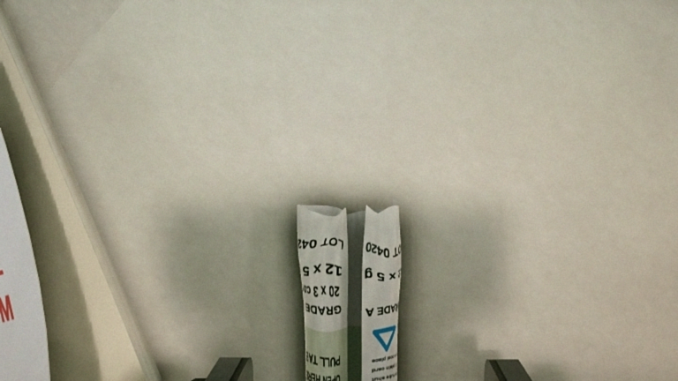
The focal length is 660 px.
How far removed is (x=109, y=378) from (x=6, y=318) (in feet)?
0.12

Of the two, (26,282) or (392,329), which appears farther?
(392,329)

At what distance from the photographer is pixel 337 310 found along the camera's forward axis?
0.18 m

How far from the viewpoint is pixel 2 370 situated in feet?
0.54

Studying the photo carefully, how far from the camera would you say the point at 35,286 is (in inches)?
6.17

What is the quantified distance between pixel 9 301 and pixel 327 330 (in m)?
0.08

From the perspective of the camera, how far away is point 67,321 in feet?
0.60

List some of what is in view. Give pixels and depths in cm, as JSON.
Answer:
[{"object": "white printed tube", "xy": [335, 279], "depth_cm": 17.8}]

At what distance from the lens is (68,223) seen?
0.18 meters

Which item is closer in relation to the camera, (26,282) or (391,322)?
(26,282)

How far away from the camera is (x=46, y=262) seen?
18.2cm

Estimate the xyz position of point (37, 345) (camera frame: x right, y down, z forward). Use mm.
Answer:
(-71, 37, 156)

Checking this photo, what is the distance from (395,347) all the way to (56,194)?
102 millimetres

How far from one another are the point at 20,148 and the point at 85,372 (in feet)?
0.21

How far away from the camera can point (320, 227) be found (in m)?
0.18

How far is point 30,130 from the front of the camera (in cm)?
17.8

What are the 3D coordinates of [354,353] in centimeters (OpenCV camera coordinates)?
(0.4, 4.7, 19.1)
